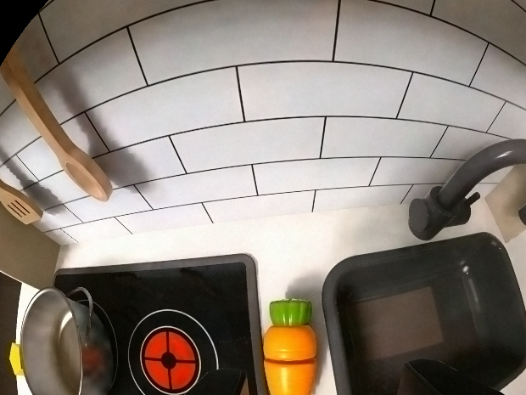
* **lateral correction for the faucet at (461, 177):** Right
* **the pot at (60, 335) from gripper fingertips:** 0.29 m
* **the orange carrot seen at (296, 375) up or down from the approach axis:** Down
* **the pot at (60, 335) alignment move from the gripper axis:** 0.27 m to the left, then 0.07 m down
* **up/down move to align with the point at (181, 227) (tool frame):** 0.05 m up
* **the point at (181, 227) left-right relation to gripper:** Left
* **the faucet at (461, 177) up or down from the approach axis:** Up
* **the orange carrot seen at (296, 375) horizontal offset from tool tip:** 0.01 m to the left
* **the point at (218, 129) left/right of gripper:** Left
